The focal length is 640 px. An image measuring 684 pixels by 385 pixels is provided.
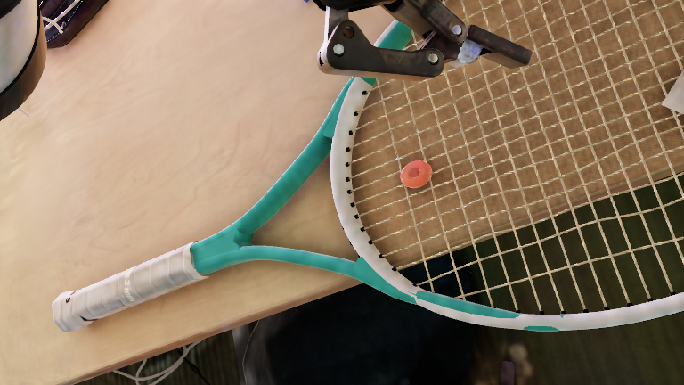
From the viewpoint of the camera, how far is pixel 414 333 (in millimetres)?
1153

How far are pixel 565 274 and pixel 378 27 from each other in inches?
30.83

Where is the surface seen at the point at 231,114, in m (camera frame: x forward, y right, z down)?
(0.591, -0.102, -0.072)

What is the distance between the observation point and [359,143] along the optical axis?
513 mm

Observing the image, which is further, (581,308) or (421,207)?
(581,308)

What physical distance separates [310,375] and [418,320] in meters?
0.229

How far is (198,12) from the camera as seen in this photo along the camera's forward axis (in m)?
0.635

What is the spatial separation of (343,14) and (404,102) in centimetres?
19.1

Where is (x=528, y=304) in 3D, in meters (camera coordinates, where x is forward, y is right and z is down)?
(1.177, 0.342, 0.205)

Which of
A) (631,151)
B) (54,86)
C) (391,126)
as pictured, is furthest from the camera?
(54,86)

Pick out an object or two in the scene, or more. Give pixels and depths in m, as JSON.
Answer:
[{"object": "racket", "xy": [182, 259], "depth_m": 0.553}]

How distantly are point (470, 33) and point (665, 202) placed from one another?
906 mm

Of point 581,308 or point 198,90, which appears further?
point 581,308

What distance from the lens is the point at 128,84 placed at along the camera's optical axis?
675 mm

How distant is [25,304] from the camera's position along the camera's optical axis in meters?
0.711

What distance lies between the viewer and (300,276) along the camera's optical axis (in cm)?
52.3

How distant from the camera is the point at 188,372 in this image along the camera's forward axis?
1583 mm

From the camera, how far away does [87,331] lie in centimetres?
65.0
